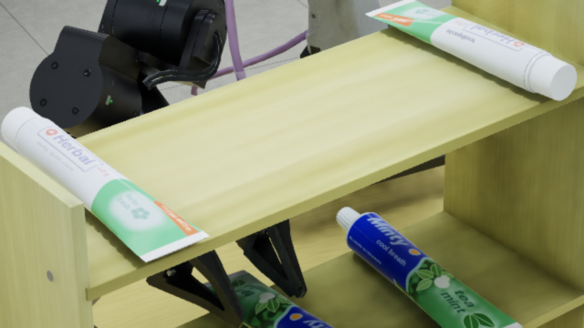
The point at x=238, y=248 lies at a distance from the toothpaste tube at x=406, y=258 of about 0.42 m.
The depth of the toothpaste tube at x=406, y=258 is 1.24 m.
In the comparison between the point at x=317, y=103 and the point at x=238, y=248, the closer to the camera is the point at x=317, y=103.
